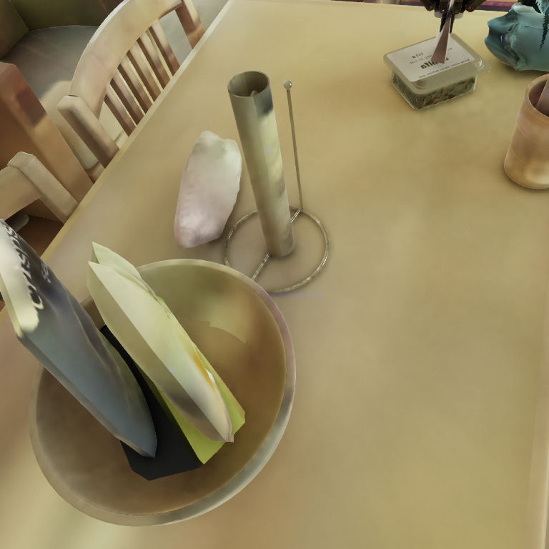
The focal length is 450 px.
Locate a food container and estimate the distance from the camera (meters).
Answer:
[409,97], 0.797 meters

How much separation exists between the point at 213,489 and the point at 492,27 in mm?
843

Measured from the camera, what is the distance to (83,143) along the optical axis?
1.47 meters

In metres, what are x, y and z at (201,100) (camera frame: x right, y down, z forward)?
(-0.145, -0.345, 0.892)

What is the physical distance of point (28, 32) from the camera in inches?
71.37

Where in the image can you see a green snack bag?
(169, 349)

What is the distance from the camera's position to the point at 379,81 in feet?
2.80

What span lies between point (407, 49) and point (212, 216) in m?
0.47

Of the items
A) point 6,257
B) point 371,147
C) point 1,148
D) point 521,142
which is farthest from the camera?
point 1,148

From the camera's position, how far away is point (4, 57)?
5.692ft

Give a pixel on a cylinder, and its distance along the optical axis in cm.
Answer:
(274,215), 58.2 cm

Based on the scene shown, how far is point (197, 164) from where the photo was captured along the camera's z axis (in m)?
0.66

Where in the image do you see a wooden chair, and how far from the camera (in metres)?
(134, 21), 0.925 metres

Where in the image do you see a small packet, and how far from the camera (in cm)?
(443,44), 72.2 cm

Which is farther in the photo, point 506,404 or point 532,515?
point 506,404

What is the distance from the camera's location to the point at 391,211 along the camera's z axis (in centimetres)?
68.9

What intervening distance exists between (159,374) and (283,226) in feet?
1.09

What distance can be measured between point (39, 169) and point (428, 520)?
0.73 metres

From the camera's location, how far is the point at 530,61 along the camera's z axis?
0.78 meters

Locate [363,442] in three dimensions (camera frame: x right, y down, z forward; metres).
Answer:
(0.103, 0.194, 0.521)

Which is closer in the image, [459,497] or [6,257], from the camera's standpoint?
[6,257]

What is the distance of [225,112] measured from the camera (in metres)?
0.86
